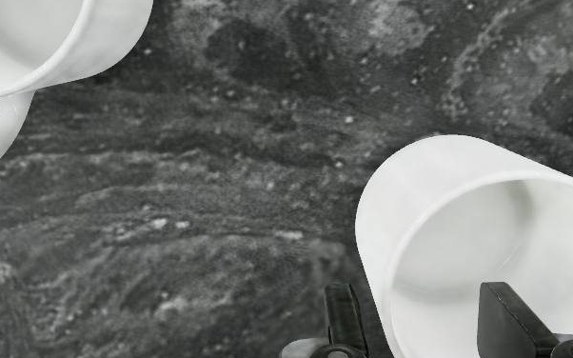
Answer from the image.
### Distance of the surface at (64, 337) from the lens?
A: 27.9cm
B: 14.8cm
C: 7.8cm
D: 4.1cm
A

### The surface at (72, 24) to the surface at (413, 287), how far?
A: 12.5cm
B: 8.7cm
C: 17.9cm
C

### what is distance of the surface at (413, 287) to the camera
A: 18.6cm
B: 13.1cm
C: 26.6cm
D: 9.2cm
C

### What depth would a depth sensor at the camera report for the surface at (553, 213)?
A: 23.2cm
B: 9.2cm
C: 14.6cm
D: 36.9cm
A

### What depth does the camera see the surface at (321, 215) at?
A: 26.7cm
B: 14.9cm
A

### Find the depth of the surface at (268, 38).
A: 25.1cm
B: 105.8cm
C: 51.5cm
A

